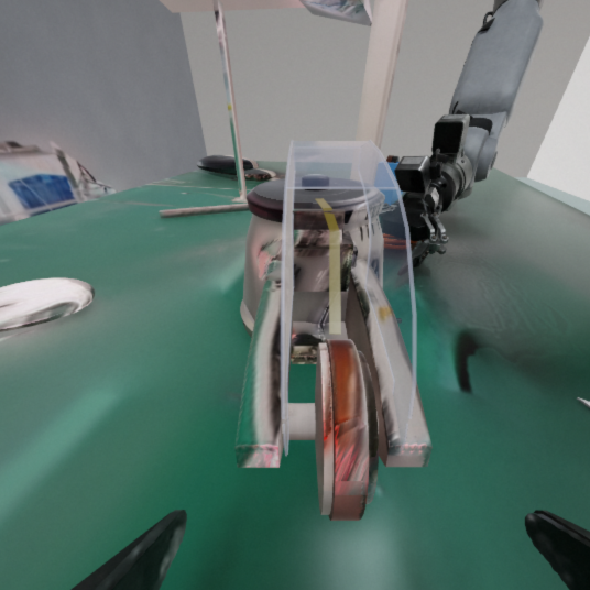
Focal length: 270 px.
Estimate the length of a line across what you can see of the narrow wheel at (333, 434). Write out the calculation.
Actual size ≈ 7.4 cm
Opposite edges: (333, 339), (333, 520)
Size in the image = 520 − 339 = 181 px
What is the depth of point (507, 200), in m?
0.784
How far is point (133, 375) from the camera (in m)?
0.255
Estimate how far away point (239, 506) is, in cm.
17.0
